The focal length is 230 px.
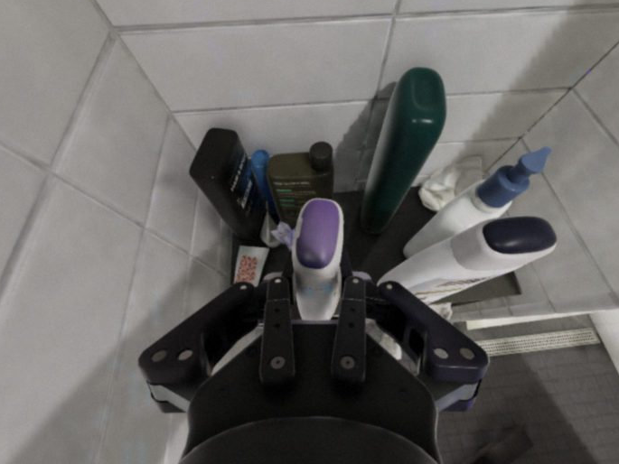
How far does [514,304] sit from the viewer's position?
1.143 ft

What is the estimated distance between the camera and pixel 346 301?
111 millimetres

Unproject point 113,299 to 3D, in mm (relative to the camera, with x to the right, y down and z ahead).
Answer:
(-133, 46, 168)

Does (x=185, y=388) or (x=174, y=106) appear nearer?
(x=185, y=388)

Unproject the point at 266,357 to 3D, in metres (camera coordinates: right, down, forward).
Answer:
(-0.015, 0.045, 0.085)

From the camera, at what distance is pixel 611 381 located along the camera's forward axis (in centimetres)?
100.4

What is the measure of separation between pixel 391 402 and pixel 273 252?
12.46 inches

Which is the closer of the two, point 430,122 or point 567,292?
point 430,122

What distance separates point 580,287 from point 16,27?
517 millimetres

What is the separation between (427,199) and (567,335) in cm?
143.2

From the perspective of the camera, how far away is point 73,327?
14.1cm

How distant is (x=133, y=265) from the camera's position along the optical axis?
0.619 feet

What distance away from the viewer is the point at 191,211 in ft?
0.933

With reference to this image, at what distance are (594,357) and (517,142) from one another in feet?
4.972

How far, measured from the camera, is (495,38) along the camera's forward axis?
0.658 ft

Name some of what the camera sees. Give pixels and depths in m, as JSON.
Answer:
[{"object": "white tube", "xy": [244, 271], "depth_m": 0.347}, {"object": "black shower gel bottle", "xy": [246, 210], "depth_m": 0.321}, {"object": "white lotion bottle", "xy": [312, 236], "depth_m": 0.131}]

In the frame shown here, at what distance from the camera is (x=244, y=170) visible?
0.291m

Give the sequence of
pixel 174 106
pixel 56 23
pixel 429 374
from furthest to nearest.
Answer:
pixel 174 106
pixel 56 23
pixel 429 374
